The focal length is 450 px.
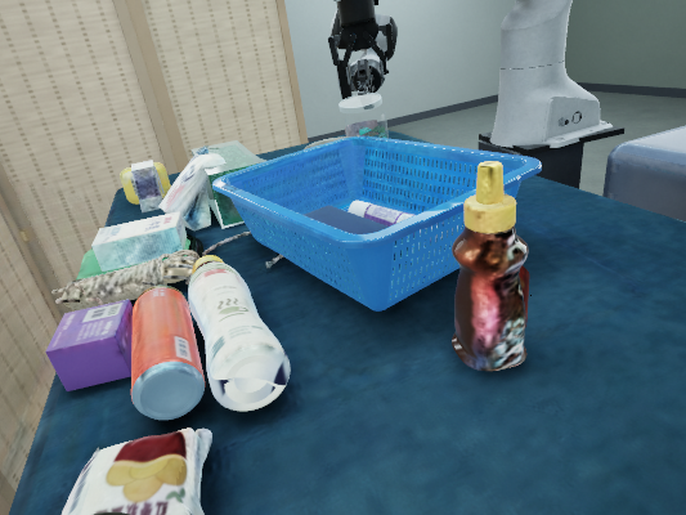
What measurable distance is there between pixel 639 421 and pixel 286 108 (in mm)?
1488

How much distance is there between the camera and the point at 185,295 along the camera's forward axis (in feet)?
1.795

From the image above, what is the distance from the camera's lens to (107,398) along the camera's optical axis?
1.300ft

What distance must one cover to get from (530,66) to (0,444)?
144.2 centimetres

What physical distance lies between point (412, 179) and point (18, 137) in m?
1.166

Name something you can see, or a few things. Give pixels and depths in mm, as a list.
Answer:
- blue basket (340, 160): 724 mm
- red can (153, 386): 347 mm
- brown sauce bottle (494, 307): 341 mm
- white drink bottle (251, 354): 337 mm
- small purple box (94, 358): 402 mm

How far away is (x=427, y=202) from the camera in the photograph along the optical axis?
0.629m

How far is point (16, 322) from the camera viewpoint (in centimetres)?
119.9

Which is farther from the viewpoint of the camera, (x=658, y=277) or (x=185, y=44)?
(x=185, y=44)

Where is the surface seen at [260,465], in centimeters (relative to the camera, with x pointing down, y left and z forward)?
(14.6, 5.8, 31.4)

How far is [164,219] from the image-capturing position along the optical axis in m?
0.616

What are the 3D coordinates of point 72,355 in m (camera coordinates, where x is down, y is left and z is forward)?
(0.089, 0.244, 0.396)

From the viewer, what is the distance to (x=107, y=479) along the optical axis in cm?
27.6

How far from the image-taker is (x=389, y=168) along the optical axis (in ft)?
2.225

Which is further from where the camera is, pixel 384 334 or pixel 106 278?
pixel 106 278

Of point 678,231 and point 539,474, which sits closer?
point 539,474

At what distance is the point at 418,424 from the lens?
1.083ft

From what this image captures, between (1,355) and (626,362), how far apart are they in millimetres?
1352
